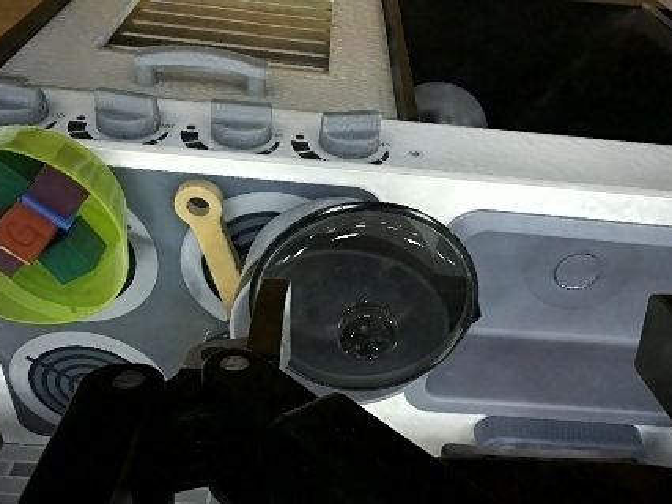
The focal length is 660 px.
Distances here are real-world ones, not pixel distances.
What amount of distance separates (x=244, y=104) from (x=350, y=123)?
0.221 ft

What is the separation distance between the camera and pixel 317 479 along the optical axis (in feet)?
0.319

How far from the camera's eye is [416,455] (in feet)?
0.288

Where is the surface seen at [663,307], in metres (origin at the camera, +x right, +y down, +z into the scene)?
(0.076, 0.013, 0.152)

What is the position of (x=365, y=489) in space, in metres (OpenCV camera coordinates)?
(0.004, 0.030, 0.083)

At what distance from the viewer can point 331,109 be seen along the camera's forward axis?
18.94 inches

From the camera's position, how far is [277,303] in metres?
0.145

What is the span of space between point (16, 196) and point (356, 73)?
0.288 metres

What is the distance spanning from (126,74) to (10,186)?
170mm

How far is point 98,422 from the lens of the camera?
99 mm

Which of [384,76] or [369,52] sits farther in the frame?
[369,52]

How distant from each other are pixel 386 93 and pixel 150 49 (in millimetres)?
178

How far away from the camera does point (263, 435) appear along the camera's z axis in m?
0.101

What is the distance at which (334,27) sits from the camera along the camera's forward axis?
61.8 cm

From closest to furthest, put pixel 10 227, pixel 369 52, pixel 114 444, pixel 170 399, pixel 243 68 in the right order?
pixel 114 444
pixel 170 399
pixel 10 227
pixel 243 68
pixel 369 52

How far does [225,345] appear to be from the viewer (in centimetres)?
13.3
